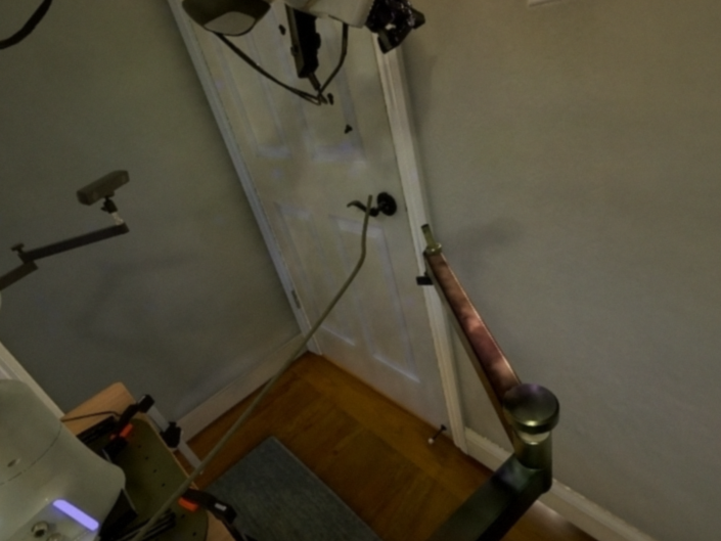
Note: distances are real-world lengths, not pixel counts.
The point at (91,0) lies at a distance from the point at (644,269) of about 1.587 m.
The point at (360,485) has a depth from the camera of 1.391 m.
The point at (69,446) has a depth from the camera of 0.561 m.
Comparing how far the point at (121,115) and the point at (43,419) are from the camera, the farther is the point at (121,115).
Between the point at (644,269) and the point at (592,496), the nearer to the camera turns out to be the point at (644,269).
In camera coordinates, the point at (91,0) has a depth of 1.209 m.
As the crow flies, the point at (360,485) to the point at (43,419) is 1.094 m.
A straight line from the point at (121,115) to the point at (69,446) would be 1.132 m long.
